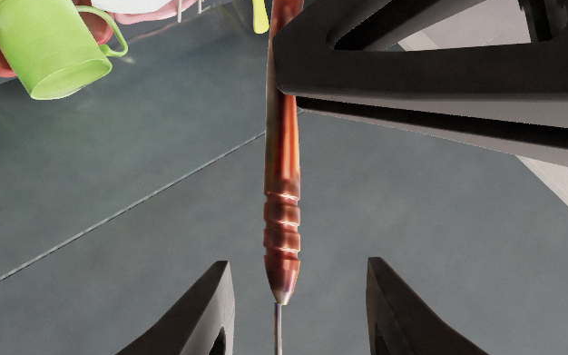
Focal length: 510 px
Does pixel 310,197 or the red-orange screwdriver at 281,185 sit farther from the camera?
Pixel 310,197 is more distant.
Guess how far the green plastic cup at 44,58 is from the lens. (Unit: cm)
Roughly 45.5 cm from the viewpoint.
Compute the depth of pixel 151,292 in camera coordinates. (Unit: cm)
It's 49.0 cm away.
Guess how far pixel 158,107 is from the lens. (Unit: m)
About 0.612 m.
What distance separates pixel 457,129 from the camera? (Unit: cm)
I'd estimate 11.9 cm.
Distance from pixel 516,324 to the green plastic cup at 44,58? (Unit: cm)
Straight line: 57.3 cm.
